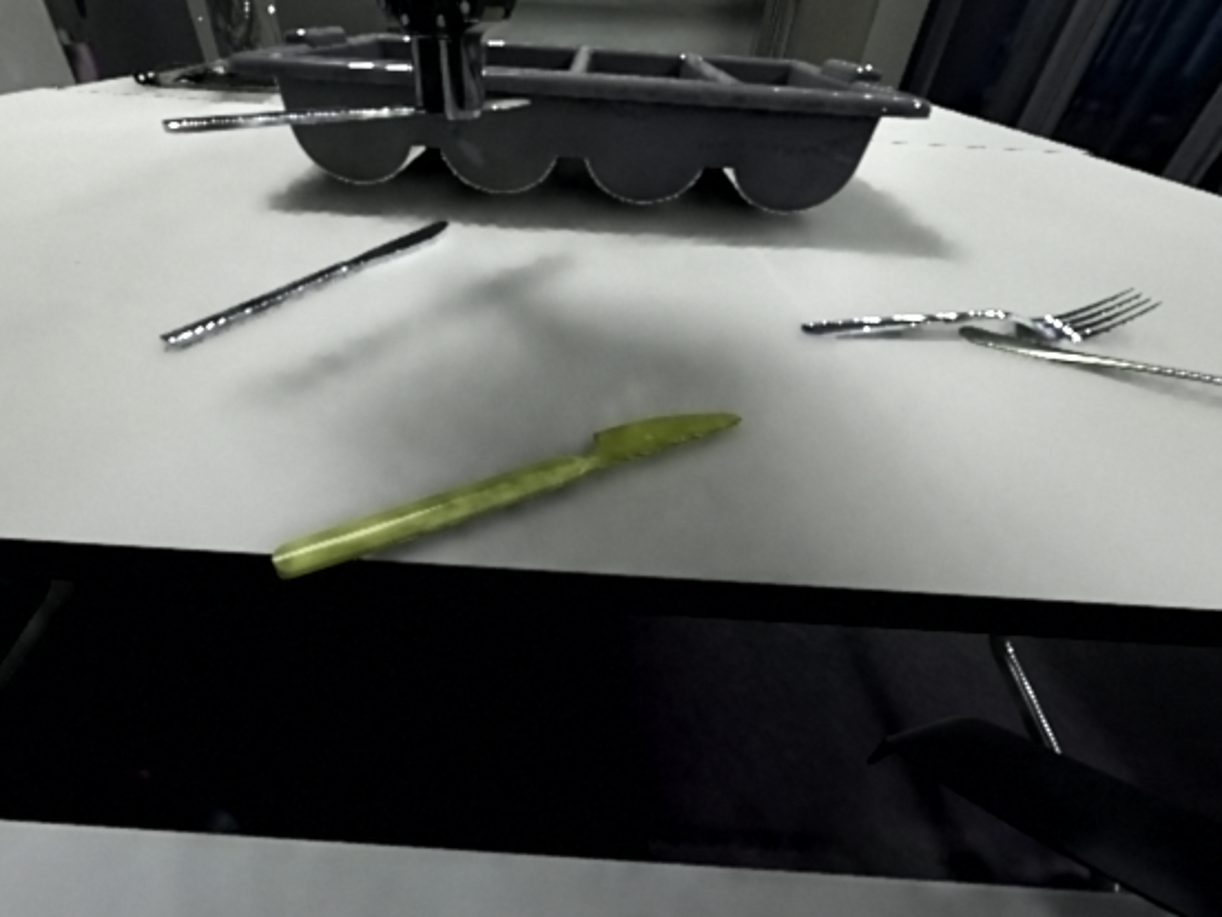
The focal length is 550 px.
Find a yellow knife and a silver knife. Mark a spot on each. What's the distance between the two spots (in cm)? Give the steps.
Yellow knife: at (625, 437), depth ≈ 22.1 cm
Silver knife: at (198, 125), depth ≈ 21.9 cm
Gap across the image ≈ 21.2 cm
Depth gap = 22.1 − 21.9 = 0.2 cm
Distance = √(gap across the image² + depth gap²) = √(21.2² + 0.2²) = 21.2 cm
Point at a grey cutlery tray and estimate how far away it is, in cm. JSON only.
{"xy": [685, 114], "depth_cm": 42.7}
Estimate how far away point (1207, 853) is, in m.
0.08
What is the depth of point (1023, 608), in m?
0.18
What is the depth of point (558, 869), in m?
0.10
